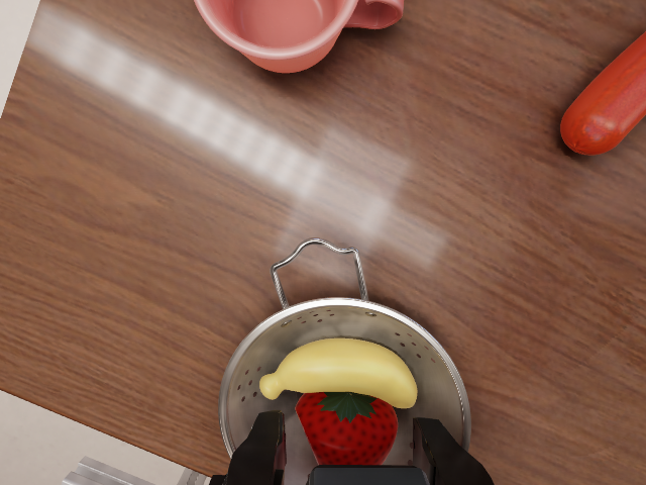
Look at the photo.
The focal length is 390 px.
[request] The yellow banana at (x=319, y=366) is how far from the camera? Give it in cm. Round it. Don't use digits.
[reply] seventeen centimetres
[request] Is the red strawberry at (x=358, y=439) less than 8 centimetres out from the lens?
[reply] no
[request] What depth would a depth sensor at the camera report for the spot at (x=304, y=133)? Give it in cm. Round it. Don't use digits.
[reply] eighteen centimetres
